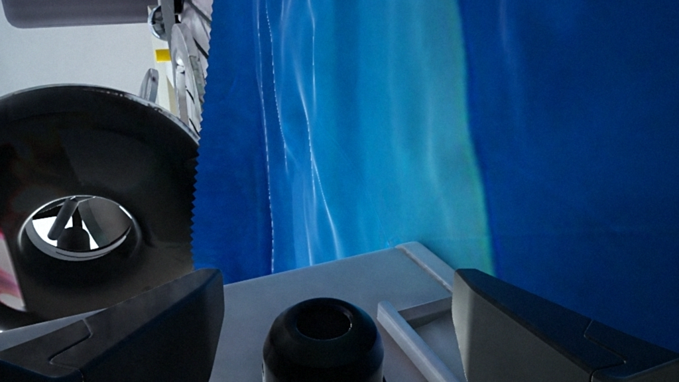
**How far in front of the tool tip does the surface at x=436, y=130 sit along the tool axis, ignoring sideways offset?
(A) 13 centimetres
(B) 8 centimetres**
B

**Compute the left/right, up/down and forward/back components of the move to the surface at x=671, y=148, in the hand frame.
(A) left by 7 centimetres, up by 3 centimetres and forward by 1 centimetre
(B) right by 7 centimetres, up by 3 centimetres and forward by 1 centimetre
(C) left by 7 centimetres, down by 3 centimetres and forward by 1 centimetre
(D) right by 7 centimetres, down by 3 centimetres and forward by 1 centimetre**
B

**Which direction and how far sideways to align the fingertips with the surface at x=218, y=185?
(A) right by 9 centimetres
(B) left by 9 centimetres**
B

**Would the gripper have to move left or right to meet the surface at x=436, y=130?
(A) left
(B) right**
B

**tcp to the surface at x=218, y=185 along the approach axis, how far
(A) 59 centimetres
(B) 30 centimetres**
B

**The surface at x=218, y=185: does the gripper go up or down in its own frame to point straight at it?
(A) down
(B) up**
A

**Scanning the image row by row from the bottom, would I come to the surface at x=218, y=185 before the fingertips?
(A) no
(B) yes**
A

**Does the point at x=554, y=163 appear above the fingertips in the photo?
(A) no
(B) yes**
B

